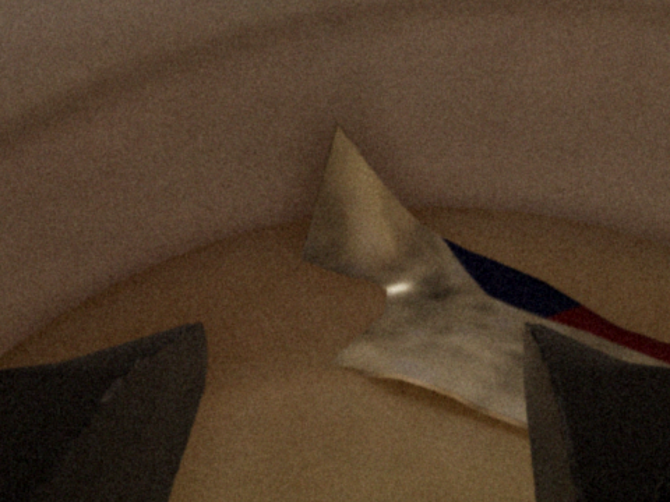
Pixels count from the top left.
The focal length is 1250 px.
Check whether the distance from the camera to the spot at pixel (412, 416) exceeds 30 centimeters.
No
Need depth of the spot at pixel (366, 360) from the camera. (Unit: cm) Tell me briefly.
From the viewpoint of this photo, the spot at pixel (366, 360) is 16.6 centimeters away.
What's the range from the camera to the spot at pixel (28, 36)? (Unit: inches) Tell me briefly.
The camera sees the spot at pixel (28, 36) at a depth of 4.9 inches.
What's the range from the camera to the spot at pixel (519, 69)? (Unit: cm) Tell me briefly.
The distance between the lens and the spot at pixel (519, 69) is 15.8 centimeters.
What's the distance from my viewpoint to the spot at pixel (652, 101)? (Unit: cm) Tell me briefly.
The spot at pixel (652, 101) appears at a camera distance of 16.6 centimeters.
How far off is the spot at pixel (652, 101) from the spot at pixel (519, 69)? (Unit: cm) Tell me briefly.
From the spot at pixel (519, 69) to the spot at pixel (652, 101) it is 2.1 centimeters.
